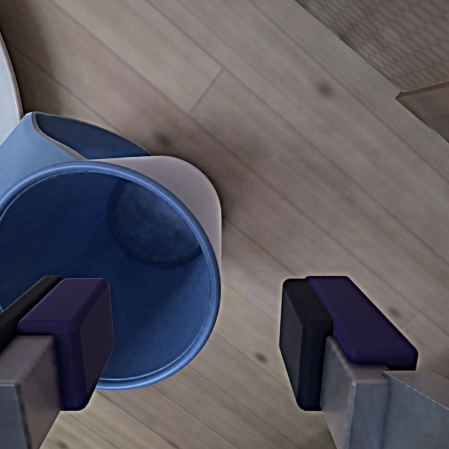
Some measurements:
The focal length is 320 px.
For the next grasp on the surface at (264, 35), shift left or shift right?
For the surface at (264, 35), it's right.
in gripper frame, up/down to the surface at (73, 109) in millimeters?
Nudge it 59 millimeters up.
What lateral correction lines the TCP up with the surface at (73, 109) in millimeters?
Estimate: 77 millimeters to the left.
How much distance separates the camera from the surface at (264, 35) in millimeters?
The surface at (264, 35) sits about 171 millimeters away.
